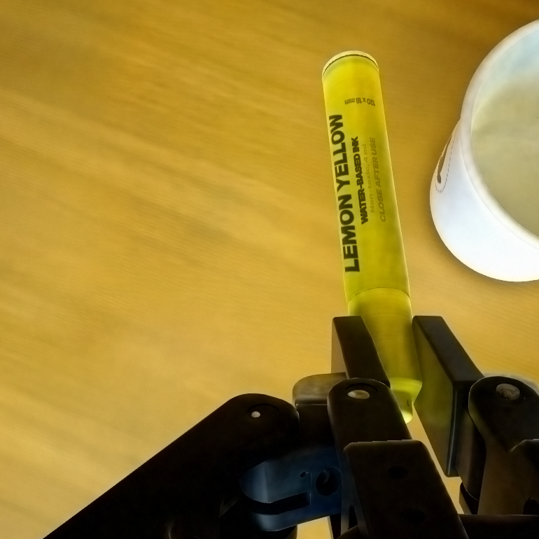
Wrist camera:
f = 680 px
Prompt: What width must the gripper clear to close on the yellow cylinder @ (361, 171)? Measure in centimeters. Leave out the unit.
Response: 1.7

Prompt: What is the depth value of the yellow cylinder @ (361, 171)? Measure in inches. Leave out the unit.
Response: 7.5

